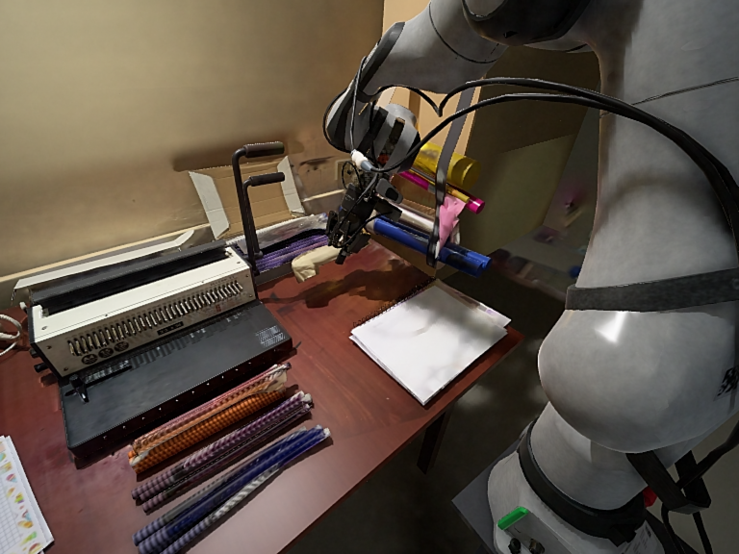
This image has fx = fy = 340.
The dark strap near (445, 158) lies at roughly 89.0 centimeters from the camera.
Comparing the point at (211, 133) and the orange spiral coils near (194, 424), the more distant object is the point at (211, 133).
Of the point at (547, 113) and the point at (473, 36), the lower depth value goes to the point at (473, 36).
Along the camera's viewing axis, the blue spiral coils near (177, 535) is 42.5 centimeters out.
Of the point at (507, 187) and the point at (138, 145), the one sitting further away is the point at (507, 187).
The distance separating the orange spiral coils near (194, 424) and the dark strap near (445, 158) is roughly 80.8 centimeters.
